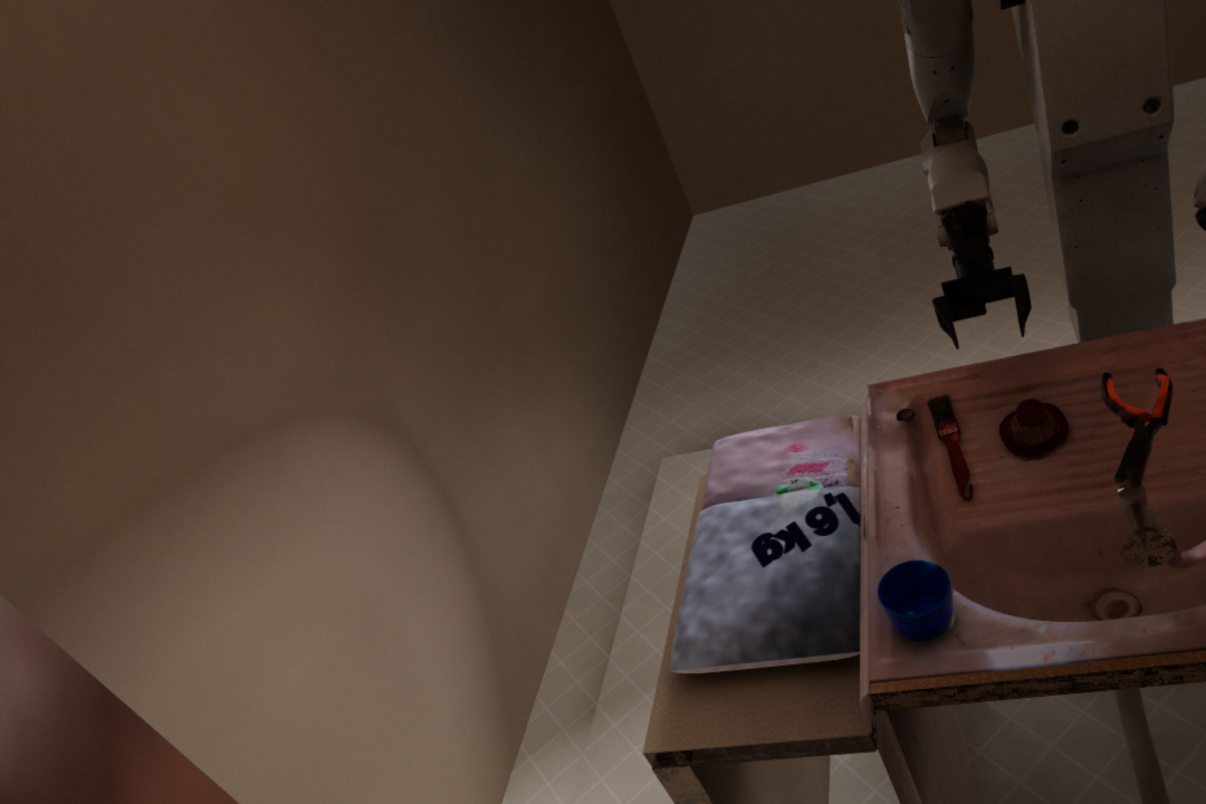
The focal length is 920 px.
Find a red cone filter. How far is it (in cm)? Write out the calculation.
Location: (1036, 423)
Opposite edges: (1010, 451), (1057, 407)
Apparent size = sqrt((1057 - 1010)**2 + (451 - 407)**2) = 64 px
True size ~ 11.0 cm
Depth = focal length * true size / apparent size = 920 * 11.0 / 64 = 158.1 cm
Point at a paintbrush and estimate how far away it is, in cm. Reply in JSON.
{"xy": [948, 434], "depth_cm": 156.4}
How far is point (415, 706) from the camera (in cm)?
206.0
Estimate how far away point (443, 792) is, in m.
2.09
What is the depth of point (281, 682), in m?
1.72
